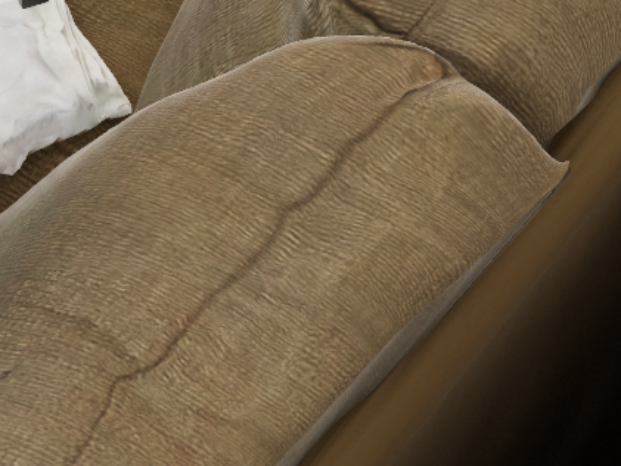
What's the distance from my viewpoint to the point at (127, 188)?
[A] 1.08 m
[B] 1.68 m
[C] 4.00 m
[D] 2.59 m
Answer: C
Give the depth of the point at (239, 118) relative to the camera.
[A] 7.07 m
[B] 4.02 m
Answer: B
distance from camera to the point at (599, 72)?
[A] 0.90 m
[B] 4.12 m
[C] 8.81 m
[D] 1.93 m
Answer: B
What's the z-distance of the point at (235, 446) from the camera?
[A] 3.85 m
[B] 24.81 m
[C] 7.16 m
[D] 13.33 m
Answer: A
For this image, determine the depth of the point at (226, 285).
[A] 3.93 m
[B] 14.34 m
[C] 9.31 m
[D] 6.05 m
Answer: A
Along the viewing direction, how far away is the point at (533, 126)?
[A] 27.15 m
[B] 14.43 m
[C] 7.67 m
[D] 4.08 m
Answer: D
How distant is the point at (306, 18) from the point at (127, 188)?
[A] 0.49 m
[B] 0.24 m
Answer: B
What's the range from the camera to the point at (306, 18)?
[A] 0.80 m
[B] 1.38 m
[C] 4.19 m
[D] 2.41 m
Answer: C
